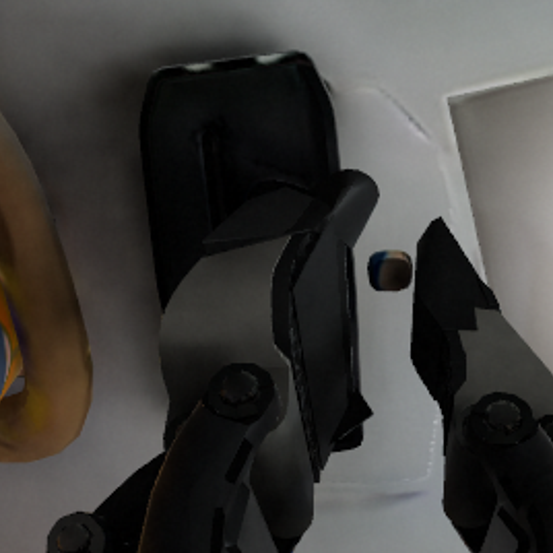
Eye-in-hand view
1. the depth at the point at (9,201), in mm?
151 mm.
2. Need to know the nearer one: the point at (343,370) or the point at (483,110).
The point at (343,370).
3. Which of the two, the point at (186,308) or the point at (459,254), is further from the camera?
The point at (459,254).
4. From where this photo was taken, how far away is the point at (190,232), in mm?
166 mm.
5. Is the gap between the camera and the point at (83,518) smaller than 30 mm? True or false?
False.
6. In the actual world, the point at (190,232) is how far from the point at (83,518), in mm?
95 mm.
